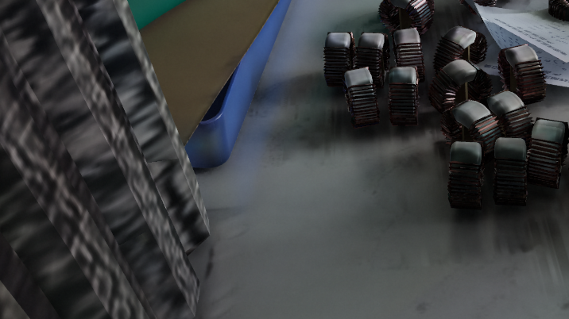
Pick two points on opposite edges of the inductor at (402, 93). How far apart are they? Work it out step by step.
True size ≈ 3.5 cm
Edges: (402, 66), (404, 125)
Size in the image = √((404 - 402)² + (125 - 66)²) = 59 px
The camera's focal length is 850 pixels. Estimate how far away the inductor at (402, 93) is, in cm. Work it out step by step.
Distance from the camera = focal length · true size / size in the image = 850 · 3.5 / 59 = 50.4 cm
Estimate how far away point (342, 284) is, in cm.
41.8
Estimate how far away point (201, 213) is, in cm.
44.9
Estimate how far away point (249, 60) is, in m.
0.55
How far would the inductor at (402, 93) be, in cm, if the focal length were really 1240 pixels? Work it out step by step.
Distance from the camera = focal length · true size / size in the image = 1240 · 3.5 / 59 = 73.6 cm
